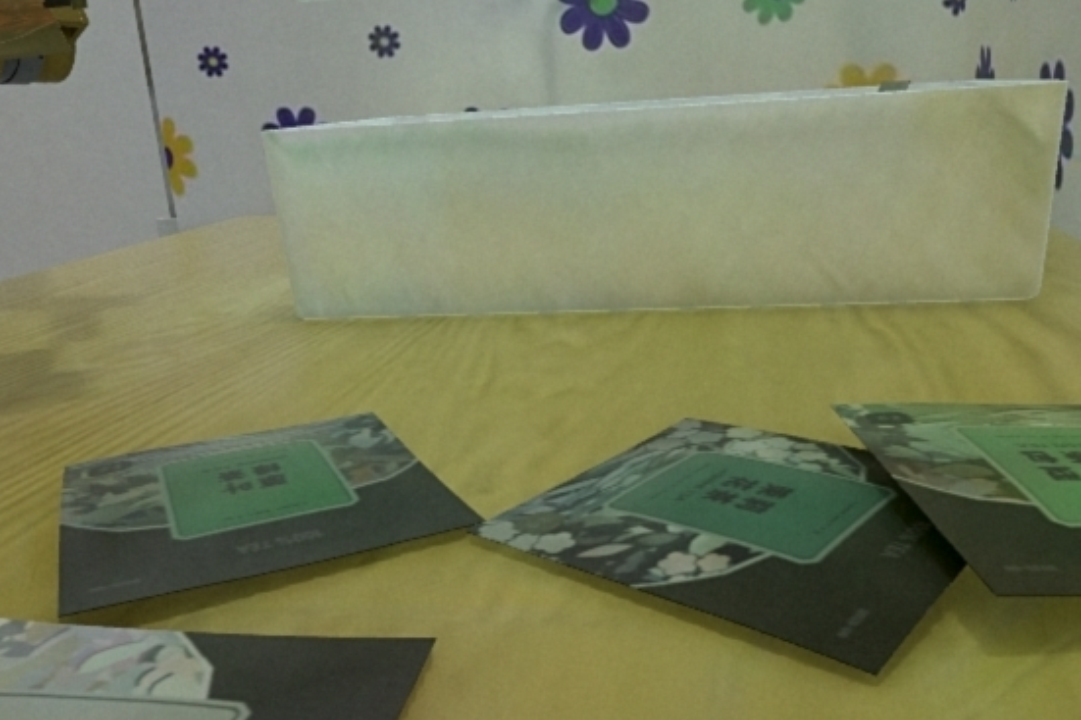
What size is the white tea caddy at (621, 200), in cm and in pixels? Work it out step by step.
Actual size: about 29.9 cm
Edge pixels: (276, 210), (1053, 188)
Apparent size = sqrt((1053 - 276)^2 + (210 - 188)^2) = 777 px
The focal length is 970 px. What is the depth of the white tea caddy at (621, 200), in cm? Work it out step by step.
Distance from the camera = focal length * actual size / apparent size = 970 * 29.9 / 777 = 37.3 cm
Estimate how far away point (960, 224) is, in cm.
35.9
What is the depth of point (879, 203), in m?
0.36
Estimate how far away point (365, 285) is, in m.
0.40
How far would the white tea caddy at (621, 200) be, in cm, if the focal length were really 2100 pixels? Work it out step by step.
Distance from the camera = focal length * actual size / apparent size = 2100 * 29.9 / 777 = 80.8 cm
